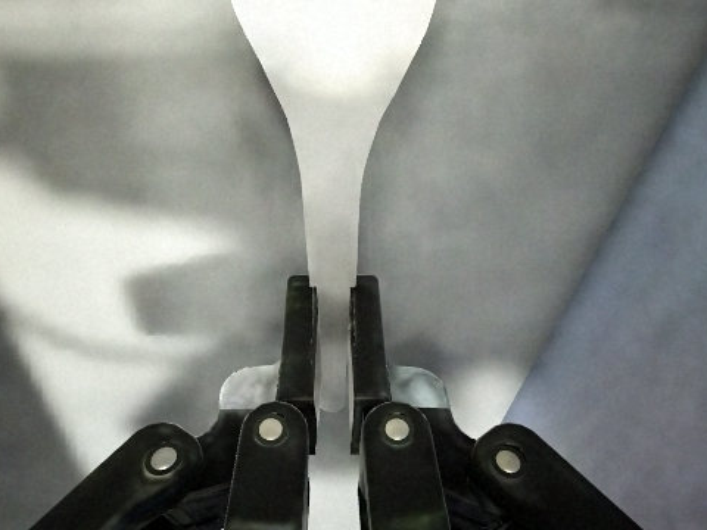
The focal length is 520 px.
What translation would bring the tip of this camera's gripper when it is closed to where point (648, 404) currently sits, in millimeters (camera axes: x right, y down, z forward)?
(82, 26, 5)

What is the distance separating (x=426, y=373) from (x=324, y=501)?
205mm

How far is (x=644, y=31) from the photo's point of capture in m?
0.121

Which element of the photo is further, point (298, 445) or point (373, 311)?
point (373, 311)

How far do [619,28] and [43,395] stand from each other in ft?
0.746

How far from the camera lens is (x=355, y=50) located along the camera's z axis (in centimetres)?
9.1

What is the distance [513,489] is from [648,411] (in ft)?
0.244

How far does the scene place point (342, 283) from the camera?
0.403ft

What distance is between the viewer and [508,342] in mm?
196

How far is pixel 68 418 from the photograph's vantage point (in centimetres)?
21.6

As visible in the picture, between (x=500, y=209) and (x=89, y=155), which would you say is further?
(x=500, y=209)

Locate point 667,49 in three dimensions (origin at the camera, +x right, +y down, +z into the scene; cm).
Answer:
(7.2, -5.0, 12.5)

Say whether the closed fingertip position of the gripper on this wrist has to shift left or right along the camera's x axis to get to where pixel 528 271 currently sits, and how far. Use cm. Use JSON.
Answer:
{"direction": "right", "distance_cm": 6.1}

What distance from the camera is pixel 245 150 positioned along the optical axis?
0.444ft

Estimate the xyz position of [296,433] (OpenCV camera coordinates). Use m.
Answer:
(-0.010, 0.029, 0.091)

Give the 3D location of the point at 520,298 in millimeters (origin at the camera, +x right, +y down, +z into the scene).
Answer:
(56, 11, 180)

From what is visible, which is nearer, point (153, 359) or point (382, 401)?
point (382, 401)

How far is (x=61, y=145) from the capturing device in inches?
5.14

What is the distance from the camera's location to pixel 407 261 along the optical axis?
6.51 inches

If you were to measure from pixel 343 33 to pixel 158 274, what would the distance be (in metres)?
0.104

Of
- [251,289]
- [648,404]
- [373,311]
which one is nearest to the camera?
[373,311]

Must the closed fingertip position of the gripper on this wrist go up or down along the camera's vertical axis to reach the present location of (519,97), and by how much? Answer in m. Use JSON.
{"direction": "up", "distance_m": 0.050}

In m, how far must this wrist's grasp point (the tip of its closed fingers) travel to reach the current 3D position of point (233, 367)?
0.080

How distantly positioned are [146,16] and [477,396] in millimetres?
180

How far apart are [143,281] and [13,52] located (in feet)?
0.243

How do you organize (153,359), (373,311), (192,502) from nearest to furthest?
1. (192,502)
2. (373,311)
3. (153,359)

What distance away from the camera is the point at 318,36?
9.0 centimetres
